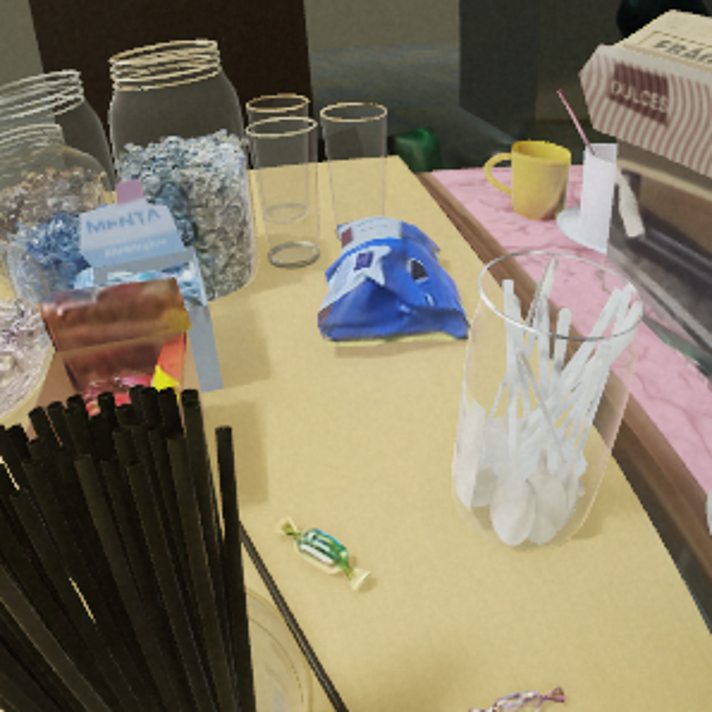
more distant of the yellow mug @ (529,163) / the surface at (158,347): the yellow mug @ (529,163)
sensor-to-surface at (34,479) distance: 18.2 centimeters
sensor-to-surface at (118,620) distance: 20.9 centimeters
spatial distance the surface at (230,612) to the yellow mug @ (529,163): 64.7 centimeters
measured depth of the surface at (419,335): 54.4 centimeters
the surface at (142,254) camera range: 52.1 centimeters
